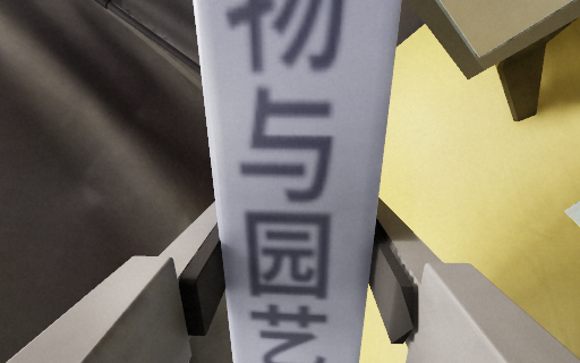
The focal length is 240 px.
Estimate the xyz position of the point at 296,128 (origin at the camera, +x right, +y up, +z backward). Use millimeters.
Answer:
(1, 9, -41)

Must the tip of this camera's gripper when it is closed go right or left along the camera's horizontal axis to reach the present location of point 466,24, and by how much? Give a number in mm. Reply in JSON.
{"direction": "right", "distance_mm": 160}

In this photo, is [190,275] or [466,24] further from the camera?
[466,24]

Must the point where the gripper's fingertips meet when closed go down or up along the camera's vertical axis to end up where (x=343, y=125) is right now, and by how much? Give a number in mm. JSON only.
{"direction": "up", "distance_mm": 17}

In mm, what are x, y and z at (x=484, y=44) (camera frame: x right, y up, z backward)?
(187, 131, -230)

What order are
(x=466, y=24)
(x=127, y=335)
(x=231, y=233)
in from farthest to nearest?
(x=466, y=24)
(x=231, y=233)
(x=127, y=335)

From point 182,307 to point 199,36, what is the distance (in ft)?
0.146

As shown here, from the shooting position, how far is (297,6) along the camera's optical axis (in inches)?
1.41

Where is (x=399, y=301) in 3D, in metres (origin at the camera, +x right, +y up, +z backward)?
(0.017, -0.019, -0.038)

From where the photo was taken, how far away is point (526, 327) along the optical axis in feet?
0.082

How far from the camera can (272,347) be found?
2.27 inches

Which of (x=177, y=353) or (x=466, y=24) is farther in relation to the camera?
(x=466, y=24)

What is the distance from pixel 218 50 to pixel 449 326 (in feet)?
0.165

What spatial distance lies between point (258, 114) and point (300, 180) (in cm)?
1.4

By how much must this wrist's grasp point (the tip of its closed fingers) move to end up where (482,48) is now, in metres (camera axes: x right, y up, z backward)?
(0.184, 0.137, -0.151)

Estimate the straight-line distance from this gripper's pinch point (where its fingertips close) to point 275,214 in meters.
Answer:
0.036

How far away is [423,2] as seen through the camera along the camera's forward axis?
8.50 inches

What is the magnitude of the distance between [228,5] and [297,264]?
47mm

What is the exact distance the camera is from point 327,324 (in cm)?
5.5

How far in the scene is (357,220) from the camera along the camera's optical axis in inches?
1.83

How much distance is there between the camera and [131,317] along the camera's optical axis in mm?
28

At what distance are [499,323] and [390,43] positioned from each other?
3.9 centimetres

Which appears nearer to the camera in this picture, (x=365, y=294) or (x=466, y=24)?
(x=365, y=294)

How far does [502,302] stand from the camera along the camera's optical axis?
2.8 centimetres

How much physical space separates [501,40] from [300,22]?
292 mm

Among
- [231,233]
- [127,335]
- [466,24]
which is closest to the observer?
[127,335]

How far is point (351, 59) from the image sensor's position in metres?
0.038
